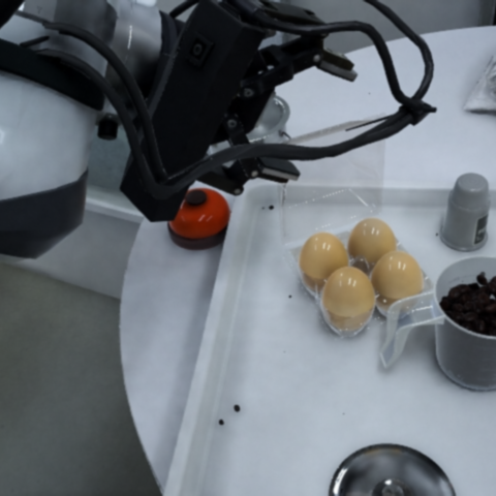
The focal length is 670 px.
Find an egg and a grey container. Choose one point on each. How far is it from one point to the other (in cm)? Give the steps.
Egg: at (330, 255), depth ≈ 58.9 cm
Grey container: at (465, 191), depth ≈ 61.9 cm
Offset in the image plane ≈ 14.1 cm
Depth offset = 61.9 - 58.9 = 3.0 cm
Total distance = sqrt(offset in the image plane^2 + depth offset^2) = sqrt(14.1^2 + 3.0^2) = 14.4 cm
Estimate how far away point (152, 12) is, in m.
0.415
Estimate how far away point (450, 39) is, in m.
0.960
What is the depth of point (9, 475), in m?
1.345
